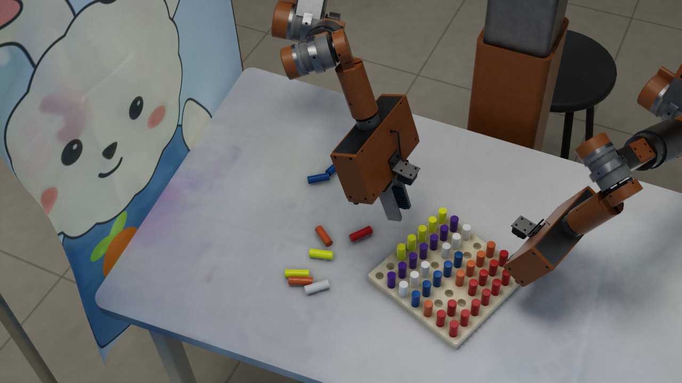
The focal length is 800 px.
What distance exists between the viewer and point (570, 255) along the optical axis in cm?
135.4

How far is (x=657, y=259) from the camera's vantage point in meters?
1.342

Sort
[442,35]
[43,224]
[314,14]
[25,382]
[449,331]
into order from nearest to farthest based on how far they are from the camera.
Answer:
[449,331], [314,14], [25,382], [43,224], [442,35]

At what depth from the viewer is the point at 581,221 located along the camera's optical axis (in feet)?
3.683

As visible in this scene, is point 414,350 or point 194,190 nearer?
point 414,350

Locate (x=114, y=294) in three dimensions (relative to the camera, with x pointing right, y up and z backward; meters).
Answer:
(-0.378, -0.172, -1.338)

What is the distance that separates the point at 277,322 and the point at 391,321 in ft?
0.598

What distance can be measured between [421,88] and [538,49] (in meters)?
1.322

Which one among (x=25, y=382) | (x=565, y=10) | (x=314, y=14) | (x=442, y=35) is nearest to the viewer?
(x=314, y=14)

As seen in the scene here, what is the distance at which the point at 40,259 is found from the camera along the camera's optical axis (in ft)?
7.620

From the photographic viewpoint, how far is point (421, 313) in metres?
1.273

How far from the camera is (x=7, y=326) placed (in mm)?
1287

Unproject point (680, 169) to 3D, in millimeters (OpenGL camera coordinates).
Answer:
(1039, 68, -2453)

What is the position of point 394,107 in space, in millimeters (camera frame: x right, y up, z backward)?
(78, 125, -1186)

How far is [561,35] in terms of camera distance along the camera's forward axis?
4.830 feet

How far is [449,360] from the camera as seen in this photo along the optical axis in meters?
1.233

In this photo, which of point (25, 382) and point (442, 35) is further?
point (442, 35)

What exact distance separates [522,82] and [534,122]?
0.099m

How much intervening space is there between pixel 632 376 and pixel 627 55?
6.123 ft

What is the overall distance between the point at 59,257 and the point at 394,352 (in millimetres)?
1406

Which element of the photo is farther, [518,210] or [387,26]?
[387,26]

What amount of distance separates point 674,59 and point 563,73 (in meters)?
0.931

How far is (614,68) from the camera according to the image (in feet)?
6.823
